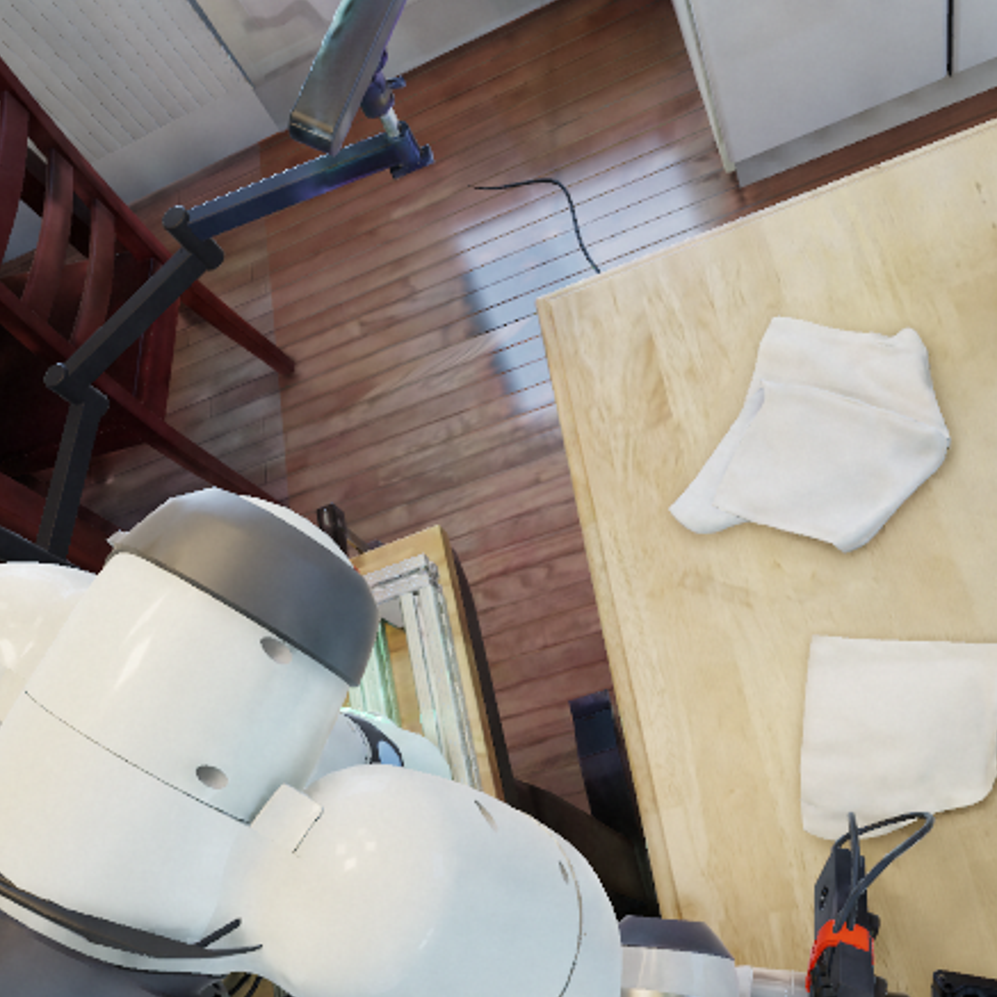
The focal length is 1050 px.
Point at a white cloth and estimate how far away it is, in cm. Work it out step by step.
Position in the image: (820, 455)
Edge pixels: (746, 399), (913, 490)
Size in the image = sqrt((913 - 746)^2 + (490 - 399)^2) = 190 px
Real size ≈ 17.4 cm
Distance = focal length * real size / size in the image = 1050 * 17.4 / 190 = 96.2 cm
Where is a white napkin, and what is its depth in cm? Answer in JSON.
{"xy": [934, 754], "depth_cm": 81.3}
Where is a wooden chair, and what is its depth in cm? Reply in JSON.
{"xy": [17, 329], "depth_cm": 169.1}
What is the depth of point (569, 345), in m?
1.074
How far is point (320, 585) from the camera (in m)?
0.379
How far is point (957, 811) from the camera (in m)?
0.806
